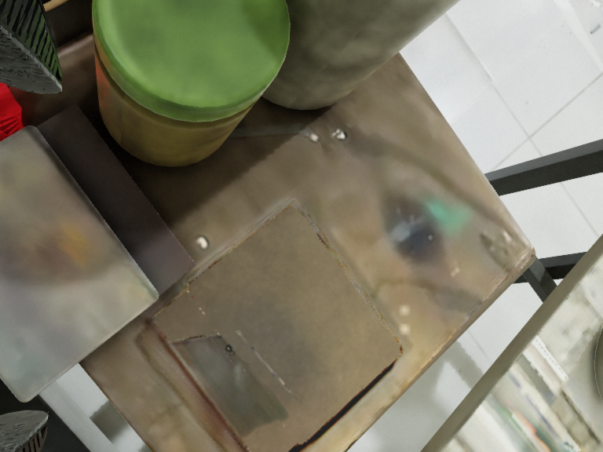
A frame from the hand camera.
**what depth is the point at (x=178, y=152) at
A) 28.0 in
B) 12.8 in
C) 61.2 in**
B

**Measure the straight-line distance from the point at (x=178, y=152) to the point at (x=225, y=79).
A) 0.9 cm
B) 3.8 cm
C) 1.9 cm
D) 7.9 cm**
D

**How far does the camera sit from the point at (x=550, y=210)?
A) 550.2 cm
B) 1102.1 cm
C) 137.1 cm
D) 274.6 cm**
C

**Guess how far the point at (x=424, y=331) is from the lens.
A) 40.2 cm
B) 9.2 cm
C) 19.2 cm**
A

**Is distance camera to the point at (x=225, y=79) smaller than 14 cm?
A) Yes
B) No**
B

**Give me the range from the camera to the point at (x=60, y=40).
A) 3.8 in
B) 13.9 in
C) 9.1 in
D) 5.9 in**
B

